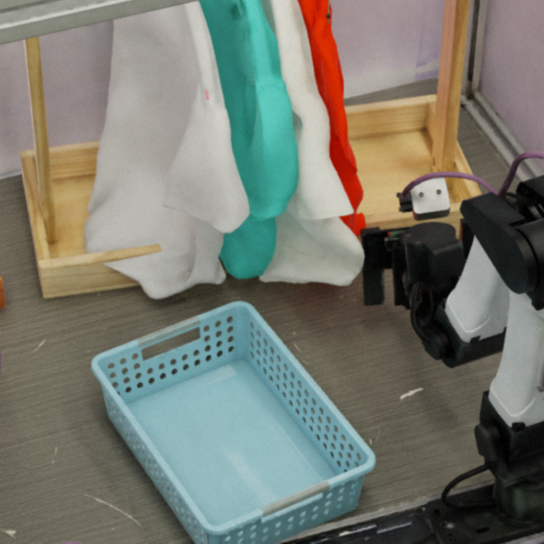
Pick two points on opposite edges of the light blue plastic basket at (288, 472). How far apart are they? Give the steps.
True span ≈ 21.5 cm
Edges: (152, 482), (309, 374)
Apparent span = sqrt((309 - 152)^2 + (482 - 374)^2) = 191 px
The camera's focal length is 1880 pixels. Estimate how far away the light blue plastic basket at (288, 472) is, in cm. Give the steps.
Depth = focal length * true span / apparent span = 1880 * 21.5 / 191 = 211.6 cm
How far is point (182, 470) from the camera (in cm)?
214.4
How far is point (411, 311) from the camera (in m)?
2.055
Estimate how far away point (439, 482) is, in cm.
210.1
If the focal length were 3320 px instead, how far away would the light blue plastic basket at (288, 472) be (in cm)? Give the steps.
Depth = focal length * true span / apparent span = 3320 * 21.5 / 191 = 373.7 cm
